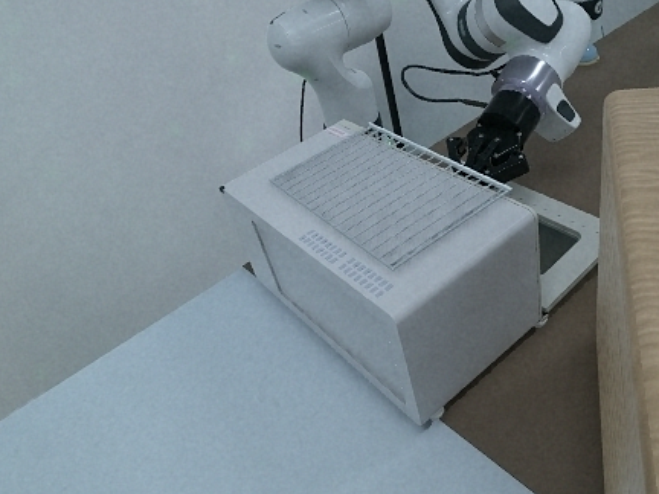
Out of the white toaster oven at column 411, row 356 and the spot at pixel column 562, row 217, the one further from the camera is the spot at pixel column 562, row 217.
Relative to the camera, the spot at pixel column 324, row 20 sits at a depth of 40.2 inches.
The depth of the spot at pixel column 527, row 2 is 30.8 inches.
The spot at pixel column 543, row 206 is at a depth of 33.3 inches.
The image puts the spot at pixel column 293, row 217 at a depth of 28.4 inches.
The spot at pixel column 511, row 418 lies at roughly 25.8 inches from the camera.
